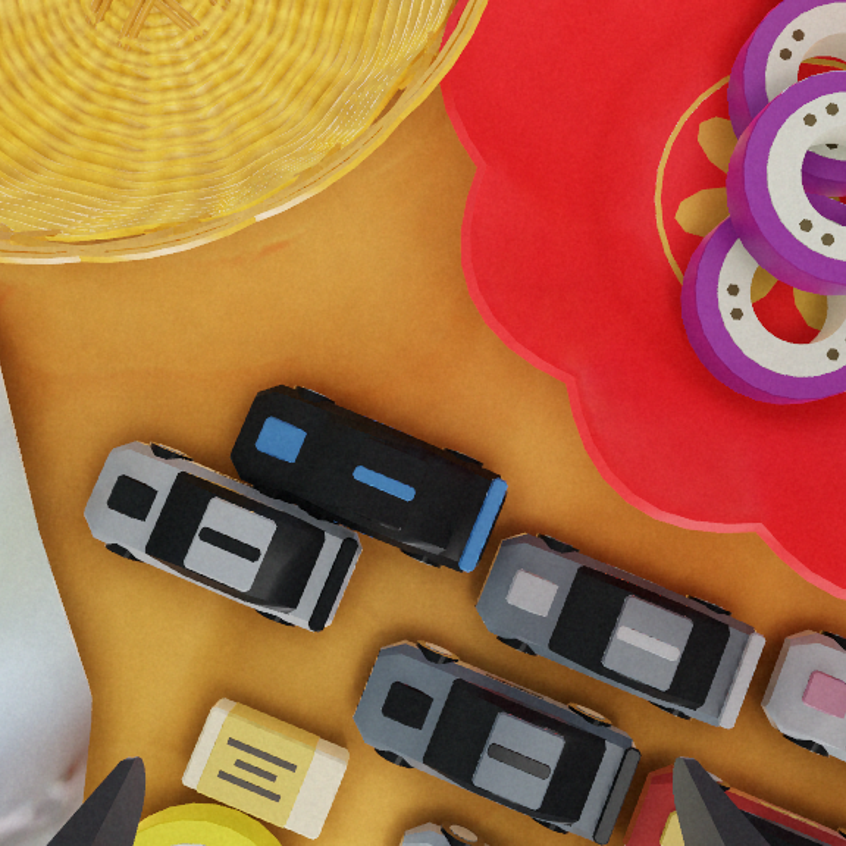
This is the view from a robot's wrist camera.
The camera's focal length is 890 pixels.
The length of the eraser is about 0.036 metres.
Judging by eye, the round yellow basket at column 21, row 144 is 0.232 metres from the camera.
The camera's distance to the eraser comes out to 0.215 metres.
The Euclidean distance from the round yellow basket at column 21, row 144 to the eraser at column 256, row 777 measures 0.172 metres.
